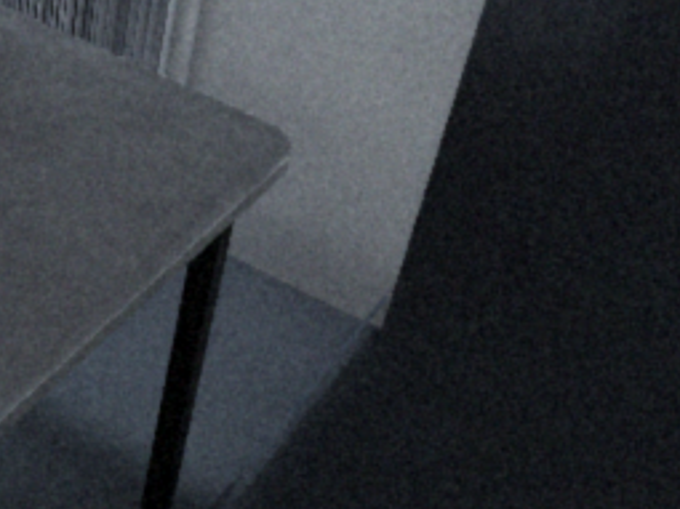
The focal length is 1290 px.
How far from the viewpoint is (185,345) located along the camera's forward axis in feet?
6.165

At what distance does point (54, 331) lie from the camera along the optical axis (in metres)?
1.271

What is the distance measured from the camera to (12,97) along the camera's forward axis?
1.599 metres

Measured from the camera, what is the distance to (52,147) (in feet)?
5.013

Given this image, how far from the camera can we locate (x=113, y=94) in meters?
1.657

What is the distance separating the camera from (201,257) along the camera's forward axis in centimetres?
178.6
